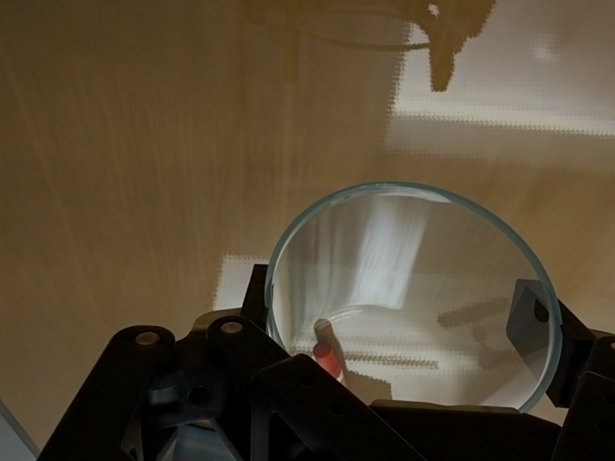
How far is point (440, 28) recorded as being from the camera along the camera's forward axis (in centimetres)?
17.7

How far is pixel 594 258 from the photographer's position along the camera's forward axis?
0.259m

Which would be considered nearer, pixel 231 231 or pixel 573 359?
pixel 573 359

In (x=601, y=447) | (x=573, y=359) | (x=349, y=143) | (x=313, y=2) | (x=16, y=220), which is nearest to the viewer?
(x=601, y=447)

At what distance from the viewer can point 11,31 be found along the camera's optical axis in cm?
18.2

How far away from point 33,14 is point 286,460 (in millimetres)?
176

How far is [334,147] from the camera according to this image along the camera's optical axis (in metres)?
0.215

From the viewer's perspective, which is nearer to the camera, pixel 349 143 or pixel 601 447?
pixel 601 447

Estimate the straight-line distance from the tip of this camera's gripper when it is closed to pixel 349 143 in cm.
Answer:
7.0

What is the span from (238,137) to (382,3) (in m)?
0.080

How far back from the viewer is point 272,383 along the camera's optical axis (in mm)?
92

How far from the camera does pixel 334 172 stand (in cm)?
22.4

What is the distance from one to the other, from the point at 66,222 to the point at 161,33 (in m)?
0.120

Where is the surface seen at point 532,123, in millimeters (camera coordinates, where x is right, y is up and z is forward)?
(93, 45, 203)

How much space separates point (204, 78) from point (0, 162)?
4.31 inches

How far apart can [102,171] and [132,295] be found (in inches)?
3.67

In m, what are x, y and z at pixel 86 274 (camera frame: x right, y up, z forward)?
(-0.127, -0.025, 0.280)

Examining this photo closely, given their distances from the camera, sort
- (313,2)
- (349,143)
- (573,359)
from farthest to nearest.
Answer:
(349,143)
(313,2)
(573,359)

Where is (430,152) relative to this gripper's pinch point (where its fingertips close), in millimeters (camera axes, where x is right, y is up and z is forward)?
(25, 53, 42)

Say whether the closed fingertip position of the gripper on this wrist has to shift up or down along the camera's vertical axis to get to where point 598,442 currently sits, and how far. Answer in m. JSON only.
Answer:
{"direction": "down", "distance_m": 0.017}

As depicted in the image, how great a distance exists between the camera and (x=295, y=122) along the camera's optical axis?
0.676 feet

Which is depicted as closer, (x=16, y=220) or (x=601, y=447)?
(x=601, y=447)

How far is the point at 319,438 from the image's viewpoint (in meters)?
0.080

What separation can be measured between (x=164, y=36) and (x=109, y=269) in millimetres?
146

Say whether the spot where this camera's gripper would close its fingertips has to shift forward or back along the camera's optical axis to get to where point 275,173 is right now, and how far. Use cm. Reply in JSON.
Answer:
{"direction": "forward", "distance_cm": 5.3}

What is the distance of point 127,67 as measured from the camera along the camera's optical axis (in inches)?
7.52

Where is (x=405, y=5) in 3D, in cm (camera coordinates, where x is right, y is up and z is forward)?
(3.4, 7.9, 17.2)
